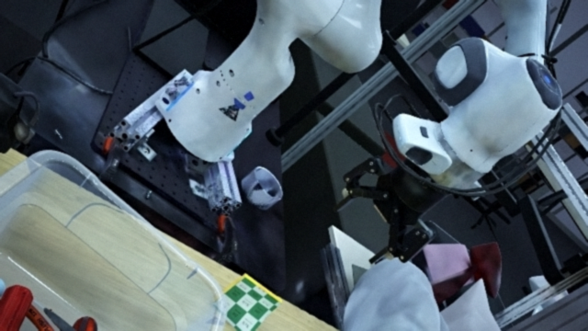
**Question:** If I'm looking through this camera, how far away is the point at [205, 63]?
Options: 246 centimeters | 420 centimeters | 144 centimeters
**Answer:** 144 centimeters

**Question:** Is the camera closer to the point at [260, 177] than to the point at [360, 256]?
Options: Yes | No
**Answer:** Yes

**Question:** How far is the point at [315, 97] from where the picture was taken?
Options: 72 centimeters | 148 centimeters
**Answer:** 148 centimeters

